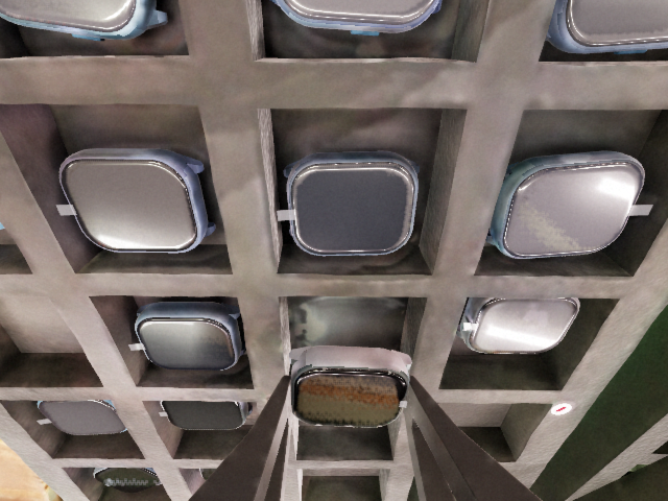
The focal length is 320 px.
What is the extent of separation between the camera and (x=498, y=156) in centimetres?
9.7

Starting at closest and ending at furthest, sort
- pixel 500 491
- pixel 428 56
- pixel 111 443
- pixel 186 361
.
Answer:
pixel 500 491, pixel 428 56, pixel 186 361, pixel 111 443

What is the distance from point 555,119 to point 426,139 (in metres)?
0.04

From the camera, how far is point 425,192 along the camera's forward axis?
0.12m

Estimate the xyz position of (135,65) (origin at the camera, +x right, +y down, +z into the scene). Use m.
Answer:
(-0.051, -0.048, 0.082)

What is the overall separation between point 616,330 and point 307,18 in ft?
0.54

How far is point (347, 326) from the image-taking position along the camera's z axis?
16.3 centimetres

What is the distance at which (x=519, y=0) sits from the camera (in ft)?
0.25

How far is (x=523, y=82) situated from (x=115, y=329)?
0.565 ft

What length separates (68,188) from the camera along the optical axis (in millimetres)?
107

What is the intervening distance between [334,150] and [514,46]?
58mm

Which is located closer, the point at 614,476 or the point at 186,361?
the point at 186,361

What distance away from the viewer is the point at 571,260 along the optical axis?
0.429 ft

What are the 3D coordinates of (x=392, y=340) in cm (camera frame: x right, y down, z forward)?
(3.0, 4.7, 16.9)

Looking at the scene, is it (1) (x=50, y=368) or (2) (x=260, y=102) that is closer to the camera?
(2) (x=260, y=102)

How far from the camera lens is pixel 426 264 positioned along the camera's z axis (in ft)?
0.41

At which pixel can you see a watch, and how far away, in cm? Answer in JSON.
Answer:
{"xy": [329, 383], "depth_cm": 11.9}

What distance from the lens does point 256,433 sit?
0.09 metres
